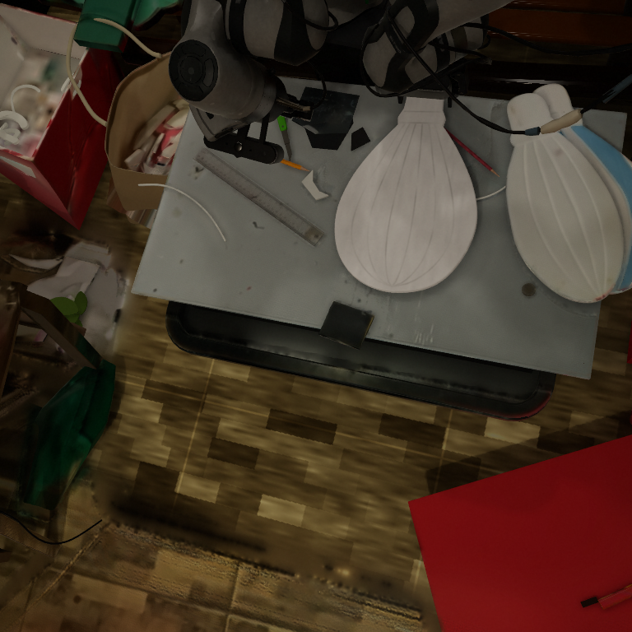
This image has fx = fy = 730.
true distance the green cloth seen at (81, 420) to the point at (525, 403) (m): 1.06
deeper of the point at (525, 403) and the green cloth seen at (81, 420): green cloth seen at (81, 420)
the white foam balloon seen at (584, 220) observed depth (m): 1.20
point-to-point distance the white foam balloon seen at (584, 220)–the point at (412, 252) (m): 0.29
